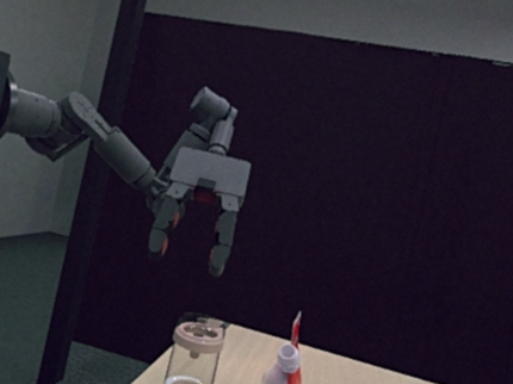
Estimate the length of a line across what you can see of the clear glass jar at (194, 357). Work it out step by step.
Real size: about 7.3 cm
Endpoints: (170, 353), (218, 362)
Size in the image = sqrt((218 - 170)^2 + (362 - 353)^2) = 49 px
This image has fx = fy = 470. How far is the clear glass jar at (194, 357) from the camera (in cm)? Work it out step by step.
Depth = focal length * real size / size in the image = 470 * 7.3 / 49 = 70.0 cm
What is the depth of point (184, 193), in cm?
105.3
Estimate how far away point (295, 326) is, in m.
0.53
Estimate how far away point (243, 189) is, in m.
1.08
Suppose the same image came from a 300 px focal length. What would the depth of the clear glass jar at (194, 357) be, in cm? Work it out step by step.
Depth = focal length * real size / size in the image = 300 * 7.3 / 49 = 44.7 cm
